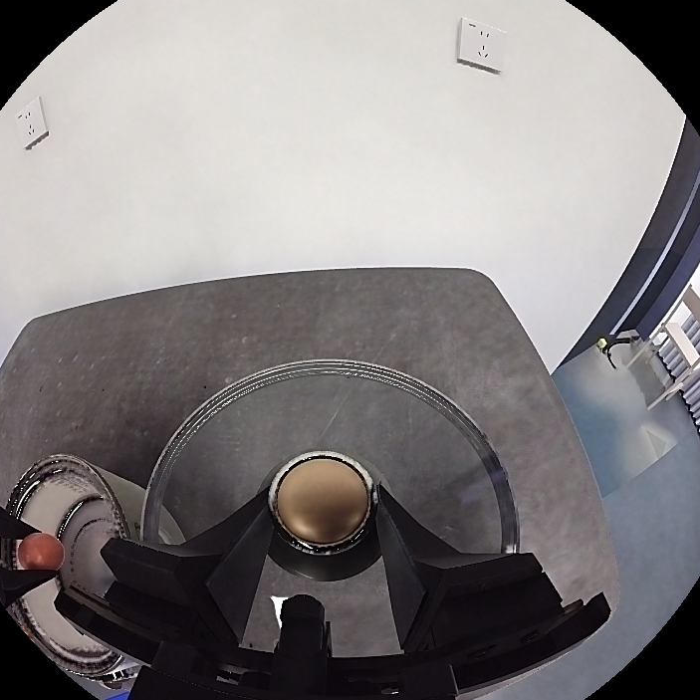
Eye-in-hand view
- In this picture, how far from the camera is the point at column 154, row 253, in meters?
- 0.504 meters.
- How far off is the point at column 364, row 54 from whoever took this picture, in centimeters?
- 28.4 centimeters.
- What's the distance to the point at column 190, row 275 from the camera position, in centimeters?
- 56.7 centimeters.
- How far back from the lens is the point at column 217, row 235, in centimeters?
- 50.9 centimeters.
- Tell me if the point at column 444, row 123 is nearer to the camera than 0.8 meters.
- Yes.
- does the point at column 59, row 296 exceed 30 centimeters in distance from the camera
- Yes.
